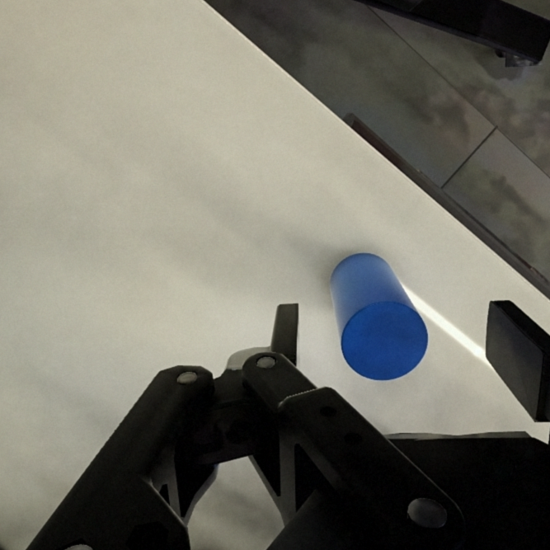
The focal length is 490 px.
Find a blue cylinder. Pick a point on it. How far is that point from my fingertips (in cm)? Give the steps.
Where the fingertips would meet: at (389, 319), depth ≈ 17.1 cm
Blue cylinder: at (370, 291), depth ≈ 17.2 cm
Forward = object depth - fingertip depth = 17.2 - 17.1 = 0.1 cm
Right of the fingertips ≈ -0.7 cm
Down from the fingertips ≈ -1.0 cm
Straight-line distance = sqrt(forward^2 + right^2 + down^2) = sqrt(0.1^2 + (-0.7)^2 + (-1.0)^2) = 1.2 cm
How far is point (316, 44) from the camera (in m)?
1.00
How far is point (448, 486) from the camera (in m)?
0.08
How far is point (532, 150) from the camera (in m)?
1.06
